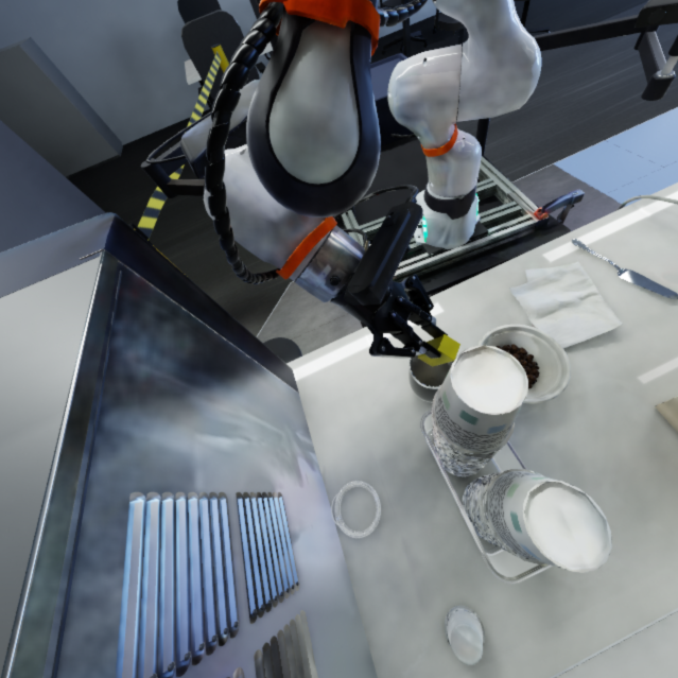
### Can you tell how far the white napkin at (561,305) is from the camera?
53.2 centimeters

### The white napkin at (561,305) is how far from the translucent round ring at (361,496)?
54.0 centimeters

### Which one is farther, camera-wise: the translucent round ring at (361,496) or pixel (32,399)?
The translucent round ring at (361,496)

